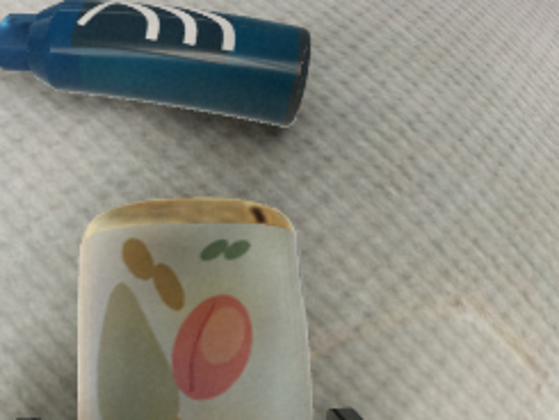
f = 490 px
Q: hey which is further back, the surface at 368,412 or the surface at 544,291
a: the surface at 544,291
b: the surface at 368,412
A: a
Q: What's the z-distance of the surface at 169,208 from the camera?
a: 26.0 centimetres
b: 11.9 centimetres
c: 5.5 centimetres
d: 56.6 centimetres
A: b
Q: The surface at 475,300: less than 10 centimetres from camera?
a: Yes
b: No
A: b
Q: Identify whichever of the blue bottle at 46,49 and the surface at 320,215 lies farther from the camera.
a: the blue bottle at 46,49
b: the surface at 320,215
A: b
Q: I need to know if the surface at 176,188 is closer than 30 centimetres to the camera.
a: No
b: Yes
A: b
